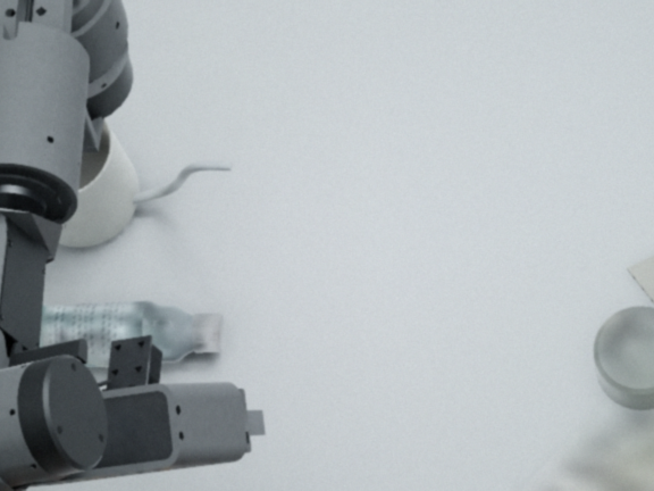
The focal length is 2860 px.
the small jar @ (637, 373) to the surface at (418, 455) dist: 0.16 m
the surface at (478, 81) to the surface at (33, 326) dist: 0.55 m
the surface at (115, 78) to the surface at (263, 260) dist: 0.28 m
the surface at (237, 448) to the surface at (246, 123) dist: 0.38 m
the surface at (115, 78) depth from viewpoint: 1.69 m
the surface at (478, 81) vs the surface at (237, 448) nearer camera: the surface at (237, 448)
